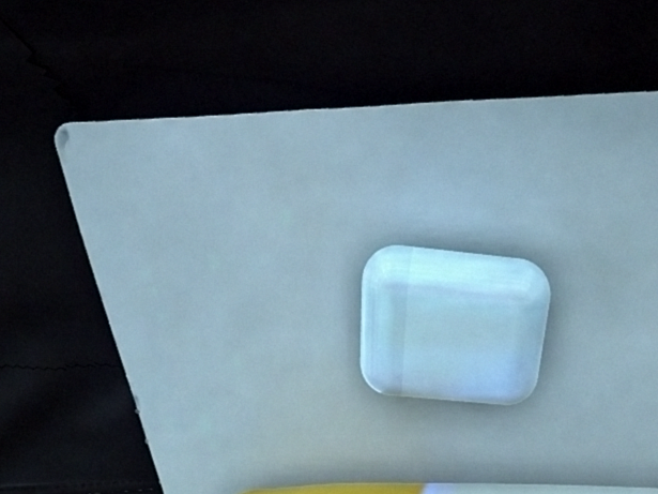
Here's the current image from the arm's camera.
- relative depth the spot at (76, 451) wrt the spot at (153, 91): 54 mm
- Distance (the spot at (146, 45), the spot at (464, 390)): 120 mm
- range to the spot at (464, 390): 149 mm
- the spot at (351, 153) z distance from camera: 155 mm
